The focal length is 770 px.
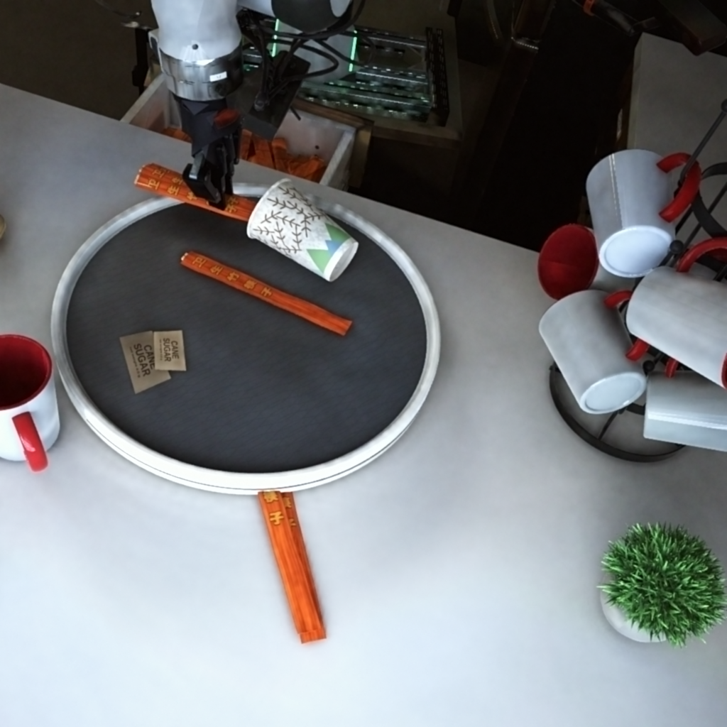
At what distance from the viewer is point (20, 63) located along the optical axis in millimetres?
2556

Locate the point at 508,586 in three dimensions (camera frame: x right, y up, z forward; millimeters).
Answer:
(151, -232, 806)

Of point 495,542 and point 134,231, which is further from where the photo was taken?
point 134,231

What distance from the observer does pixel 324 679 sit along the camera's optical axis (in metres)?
0.720

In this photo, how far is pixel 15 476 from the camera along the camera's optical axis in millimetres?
789

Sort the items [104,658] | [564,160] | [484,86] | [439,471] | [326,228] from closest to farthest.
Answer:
[104,658] < [439,471] < [326,228] < [564,160] < [484,86]

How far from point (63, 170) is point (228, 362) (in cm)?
40.8

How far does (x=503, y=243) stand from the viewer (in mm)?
1122

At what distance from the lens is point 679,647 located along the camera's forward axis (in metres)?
0.796

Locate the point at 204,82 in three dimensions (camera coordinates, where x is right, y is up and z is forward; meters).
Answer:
(-0.168, 0.297, 0.818)

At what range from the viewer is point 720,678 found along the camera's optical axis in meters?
0.784

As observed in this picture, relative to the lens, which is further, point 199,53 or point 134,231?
point 134,231

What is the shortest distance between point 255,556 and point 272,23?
116.2cm

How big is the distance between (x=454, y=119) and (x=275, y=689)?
3.800ft

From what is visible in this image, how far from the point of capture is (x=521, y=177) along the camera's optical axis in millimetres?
2064

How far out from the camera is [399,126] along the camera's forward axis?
4.863 feet

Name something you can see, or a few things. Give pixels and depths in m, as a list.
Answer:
- round grey tray [253,410]: 0.858 m
- hanging mug [590,347]: 0.809 m
- small green artificial plant [669,599]: 0.709 m
- orange stick packet [217,268]: 0.968 m

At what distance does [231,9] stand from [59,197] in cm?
39.5
